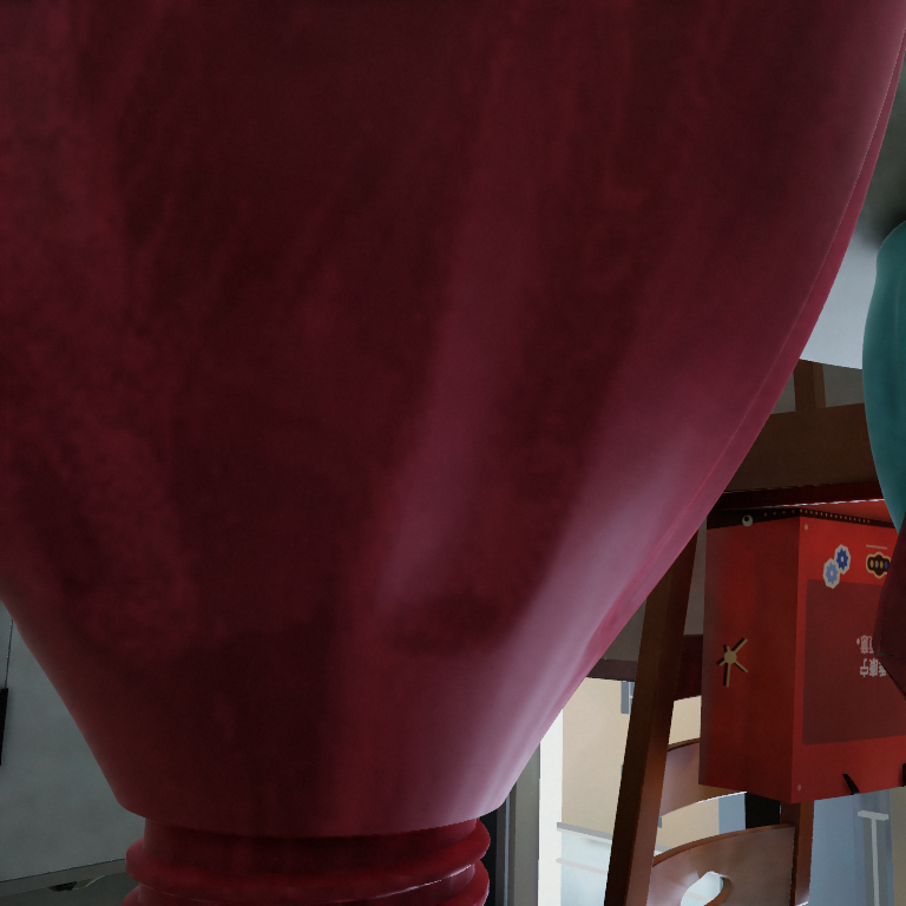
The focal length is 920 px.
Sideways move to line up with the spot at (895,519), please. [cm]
It comes to 13.2 cm right.
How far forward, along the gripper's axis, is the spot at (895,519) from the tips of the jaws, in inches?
About 6.6 in along the axis.
